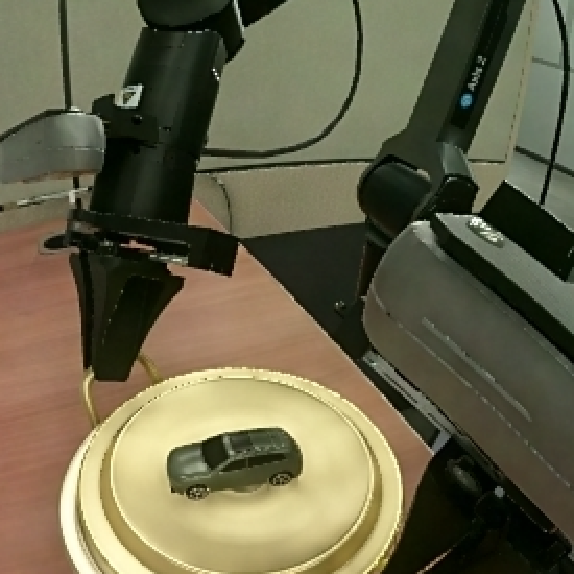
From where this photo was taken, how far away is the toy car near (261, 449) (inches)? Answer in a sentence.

The camera sees the toy car near (261, 449) at a depth of 8.6 in.

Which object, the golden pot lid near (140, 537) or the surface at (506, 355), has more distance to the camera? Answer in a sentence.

Of the golden pot lid near (140, 537) and the surface at (506, 355), the more distant from the viewpoint is the golden pot lid near (140, 537).

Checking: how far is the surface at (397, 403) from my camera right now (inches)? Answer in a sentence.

The camera is separated from the surface at (397, 403) by 55.5 in.

